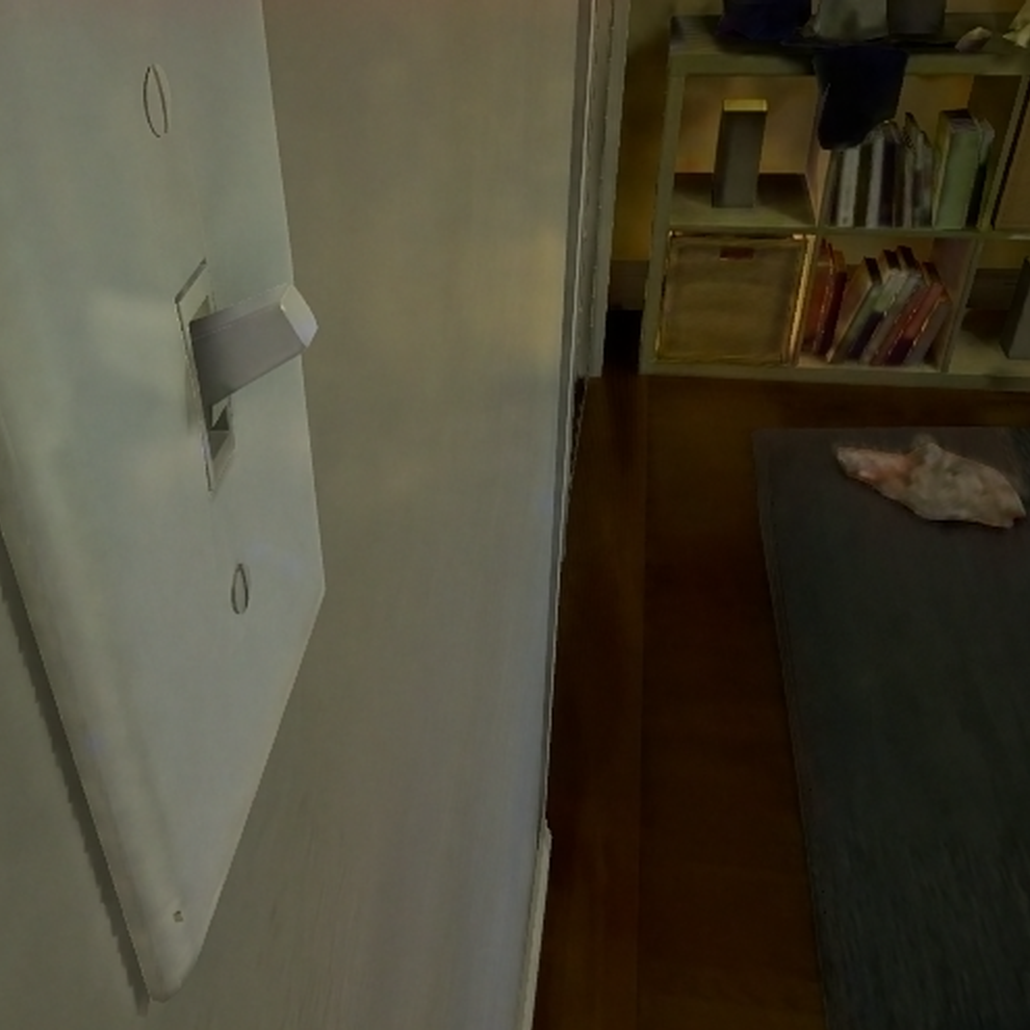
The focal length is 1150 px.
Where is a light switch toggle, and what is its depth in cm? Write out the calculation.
Pixel: (254, 350)
Opposite edges: (197, 377), (299, 293)
Apparent size = √((299 - 197)² + (377 - 293)²) = 132 px
True size ≈ 1.5 cm
Depth = focal length × true size / apparent size = 1150 × 1.5 / 132 = 13.1 cm
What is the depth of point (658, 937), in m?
1.62
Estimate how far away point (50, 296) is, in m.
0.09
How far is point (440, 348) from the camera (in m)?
0.35
